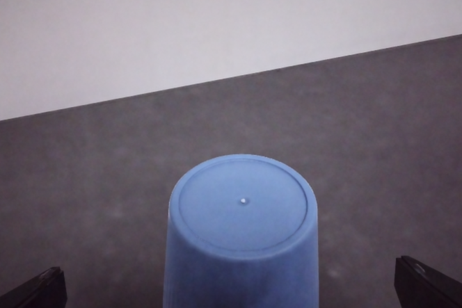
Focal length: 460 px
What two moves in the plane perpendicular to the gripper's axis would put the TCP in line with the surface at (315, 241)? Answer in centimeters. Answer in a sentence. Aligning the claw with the surface at (315, 241) in gripper coordinates takes 3.3 centimetres to the right and 1.4 centimetres down.
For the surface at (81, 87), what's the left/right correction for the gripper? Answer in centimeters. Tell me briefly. For the surface at (81, 87): 15.2 centimetres to the left.
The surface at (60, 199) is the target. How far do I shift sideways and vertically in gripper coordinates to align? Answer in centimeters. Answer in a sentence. To line the gripper up with the surface at (60, 199) in its own frame, it should move 13.9 centimetres to the left and 8.5 centimetres down.
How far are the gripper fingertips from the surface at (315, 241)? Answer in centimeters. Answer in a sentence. That's about 5.9 centimetres.
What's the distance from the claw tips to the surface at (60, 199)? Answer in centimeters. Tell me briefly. 29.6 centimetres, roughly.
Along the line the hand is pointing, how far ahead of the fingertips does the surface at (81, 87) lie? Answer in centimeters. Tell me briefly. Looks like 38.1 centimetres.
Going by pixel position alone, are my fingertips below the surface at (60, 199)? Yes.
